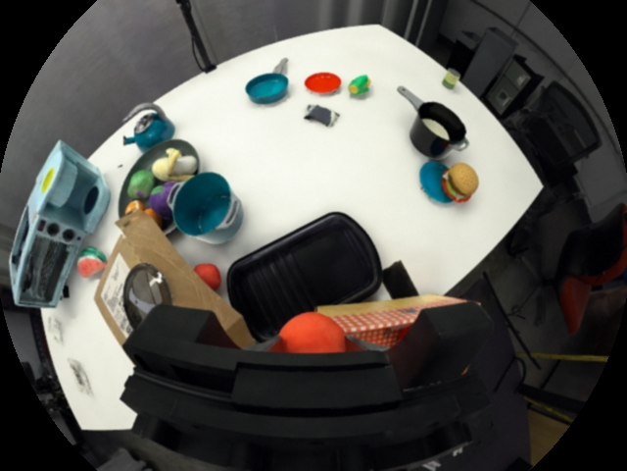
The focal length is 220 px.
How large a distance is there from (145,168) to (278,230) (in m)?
0.405

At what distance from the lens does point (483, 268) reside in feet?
3.617

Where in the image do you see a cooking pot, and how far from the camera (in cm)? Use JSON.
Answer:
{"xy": [201, 212], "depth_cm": 40.3}

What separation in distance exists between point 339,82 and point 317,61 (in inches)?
5.84

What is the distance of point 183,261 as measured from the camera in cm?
29.8

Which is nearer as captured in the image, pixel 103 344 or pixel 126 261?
pixel 126 261

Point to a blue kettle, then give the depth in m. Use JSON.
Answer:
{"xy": [158, 129], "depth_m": 0.412}

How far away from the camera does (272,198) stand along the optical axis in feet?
1.344

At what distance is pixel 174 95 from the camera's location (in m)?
0.515

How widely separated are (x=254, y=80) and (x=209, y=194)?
34.8 centimetres

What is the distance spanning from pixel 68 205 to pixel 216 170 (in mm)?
501

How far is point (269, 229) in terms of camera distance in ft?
1.296

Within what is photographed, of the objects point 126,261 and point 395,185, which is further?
point 395,185

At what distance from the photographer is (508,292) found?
1.051m

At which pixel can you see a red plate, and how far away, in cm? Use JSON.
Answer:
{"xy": [319, 80], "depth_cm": 49.2}

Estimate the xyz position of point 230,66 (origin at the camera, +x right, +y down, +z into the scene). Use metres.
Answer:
(-0.271, -0.553, 0.536)

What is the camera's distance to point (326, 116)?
0.448 metres

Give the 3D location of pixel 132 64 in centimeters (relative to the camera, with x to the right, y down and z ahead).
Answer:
(-87.6, -82.9, 56.9)

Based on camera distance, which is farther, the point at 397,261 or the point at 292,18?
the point at 292,18

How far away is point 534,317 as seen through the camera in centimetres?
98.4
